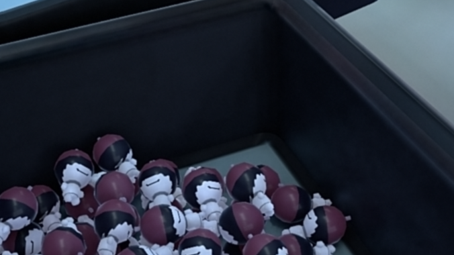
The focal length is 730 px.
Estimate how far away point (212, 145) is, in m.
0.398
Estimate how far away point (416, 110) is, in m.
0.281
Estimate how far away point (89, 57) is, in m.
0.347
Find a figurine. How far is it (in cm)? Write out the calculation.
Pixel: (170, 227)
Edge pixels: (159, 204), (180, 238)
Size in the image = √((180 - 159)² + (238 - 204)²) = 40 px
True size ≈ 1.7 cm
Distance from the camera = focal length · true size / size in the image = 730 · 1.7 / 40 = 31.0 cm
